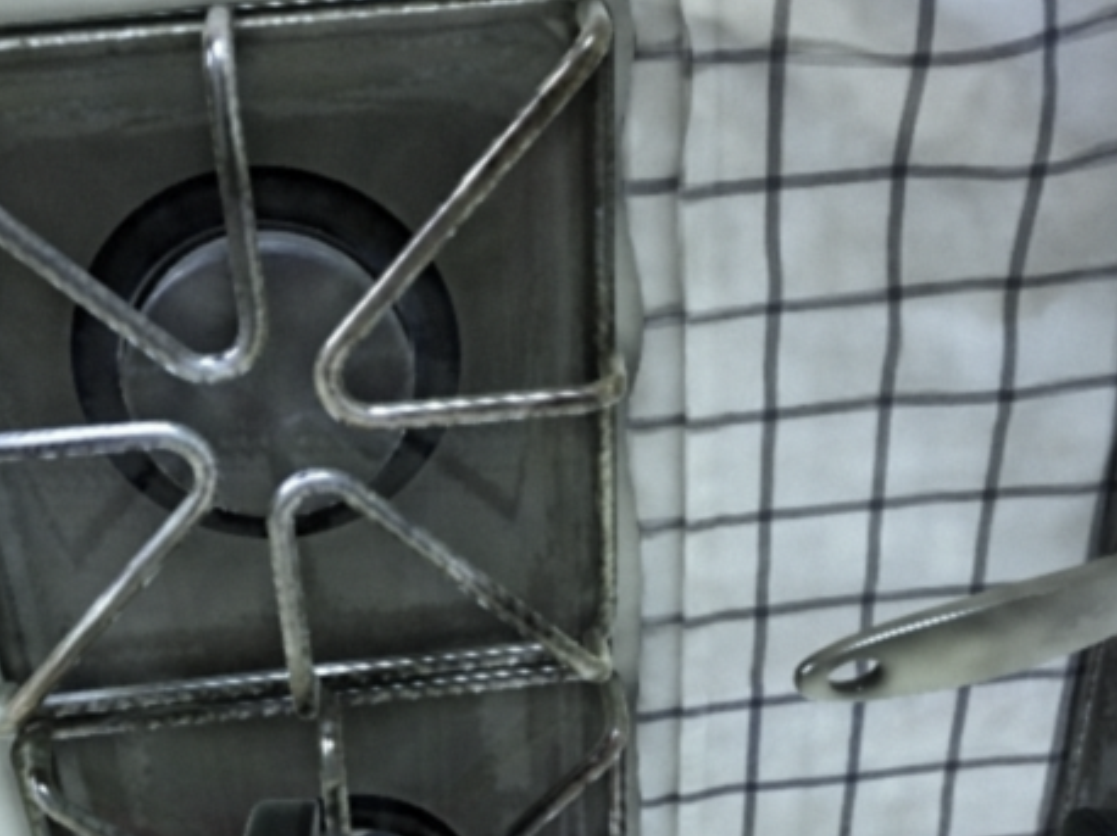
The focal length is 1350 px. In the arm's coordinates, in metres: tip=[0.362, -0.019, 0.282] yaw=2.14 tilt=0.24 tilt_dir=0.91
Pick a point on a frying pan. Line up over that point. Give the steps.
Frying pan: pixel (1086, 615)
Spot straight below the gripper: (439, 244)
Error right in the image ≈ 0.162 m
Error up in the image ≈ -0.063 m
Image right, in the arm's axes = (cos(yaw), sin(yaw)) = (cos(2.14), sin(2.14)) = (-0.539, 0.842)
Image up, in the arm's axes = (-sin(yaw), cos(yaw)) = (-0.842, -0.539)
Move = error right · image right + error up · image up = 0.162 · (-0.539, 0.842) + (-0.063) · (-0.842, -0.539) = (-0.034, 0.170) m
Target = tip + move = (0.362, -0.019) + (-0.034, 0.170) = (0.328, 0.151) m
Length of the move = √((-0.034)² + 0.170²) = 0.173 m
Lined up already (within 0.02 m)? 0.173 ≥ 0.02, so no
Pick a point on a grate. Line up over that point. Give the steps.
Grate: pixel (303, 686)
Spot straight below the gripper: (439, 244)
Error right in the image ≈ -0.045 m
Error up in the image ≈ -0.128 m
Image right, in the arm's axes = (cos(yaw), sin(yaw)) = (cos(2.14), sin(2.14)) = (-0.539, 0.842)
Image up, in the arm's axes = (-sin(yaw), cos(yaw)) = (-0.842, -0.539)
Move = error right · image right + error up · image up = -0.045 · (-0.539, 0.842) + (-0.128) · (-0.842, -0.539) = (0.132, 0.031) m
Target = tip + move = (0.362, -0.019) + (0.132, 0.031) = (0.494, 0.012) m
Length of the move = √(0.132² + 0.031²) = 0.136 m
Lined up already (within 0.02 m)? 0.136 ≥ 0.02, so no
